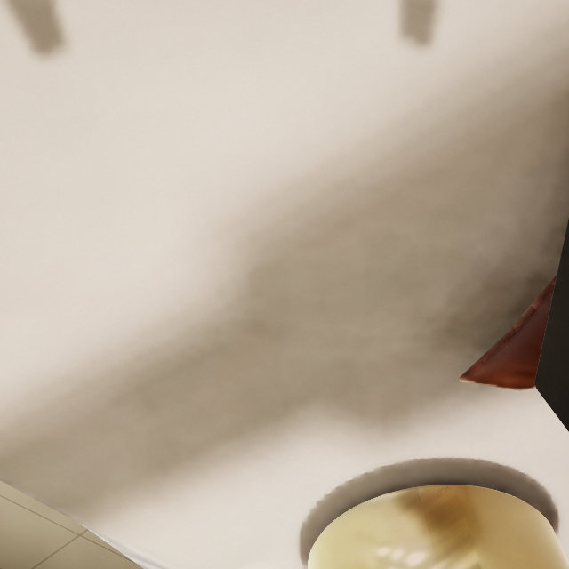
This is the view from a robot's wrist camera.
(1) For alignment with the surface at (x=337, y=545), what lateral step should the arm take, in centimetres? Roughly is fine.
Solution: Right: 3 cm.
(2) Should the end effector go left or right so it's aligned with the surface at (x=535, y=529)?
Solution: Right.
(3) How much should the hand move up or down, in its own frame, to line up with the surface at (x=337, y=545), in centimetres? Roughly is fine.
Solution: Down: 15 cm.
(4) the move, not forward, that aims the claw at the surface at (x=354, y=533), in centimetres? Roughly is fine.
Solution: Right: 4 cm; down: 15 cm.
